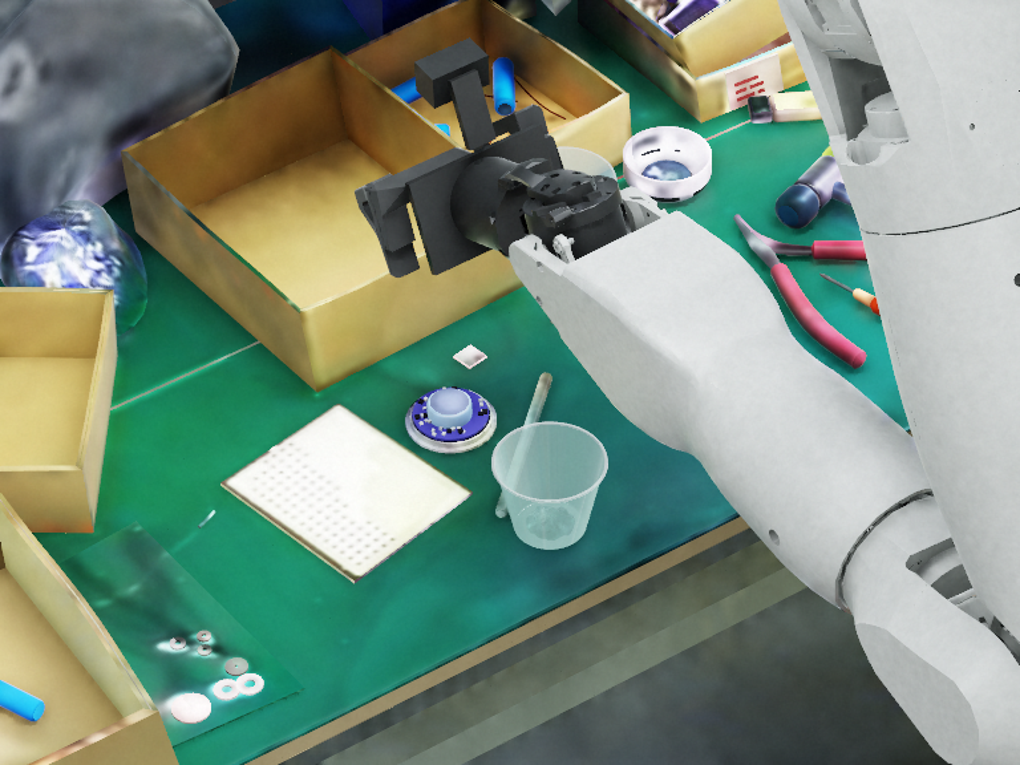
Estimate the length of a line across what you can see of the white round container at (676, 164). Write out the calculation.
True size ≈ 6.4 cm
Endpoints: (623, 164), (711, 164)
Size in pixels = 711 - 623 = 88 px
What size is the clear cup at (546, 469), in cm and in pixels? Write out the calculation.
True size ≈ 8.2 cm
Endpoints: (521, 539), (564, 423)
Size in pixels = √((564 - 521)² + (539 - 423)²) = 124 px
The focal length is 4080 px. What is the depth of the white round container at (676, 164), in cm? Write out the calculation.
Distance = focal length · true size / size in pixels = 4080 · 6.4 / 88 = 296.7 cm
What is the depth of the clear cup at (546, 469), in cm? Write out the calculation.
Distance = focal length · true size / size in pixels = 4080 · 8.2 / 124 = 269.8 cm
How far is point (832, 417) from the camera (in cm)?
236.9
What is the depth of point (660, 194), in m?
2.959
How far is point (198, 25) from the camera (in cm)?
292.4
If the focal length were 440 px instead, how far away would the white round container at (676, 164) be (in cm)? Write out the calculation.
Distance = focal length · true size / size in pixels = 440 · 6.4 / 88 = 32.0 cm
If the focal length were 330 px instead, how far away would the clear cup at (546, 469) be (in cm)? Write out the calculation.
Distance = focal length · true size / size in pixels = 330 · 8.2 / 124 = 21.8 cm
